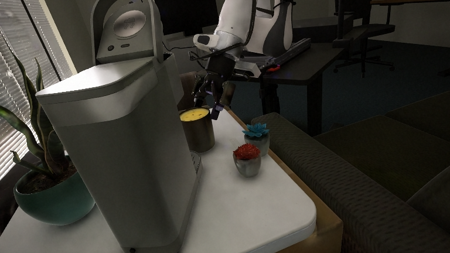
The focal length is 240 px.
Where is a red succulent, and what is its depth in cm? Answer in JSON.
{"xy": [251, 161], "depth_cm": 50.7}
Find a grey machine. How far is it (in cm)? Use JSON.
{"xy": [119, 156], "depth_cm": 30.7}
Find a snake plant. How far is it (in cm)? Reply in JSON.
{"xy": [43, 184], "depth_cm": 48.5}
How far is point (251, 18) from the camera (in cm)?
54.9
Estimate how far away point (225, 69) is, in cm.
62.7
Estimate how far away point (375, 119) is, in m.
1.118
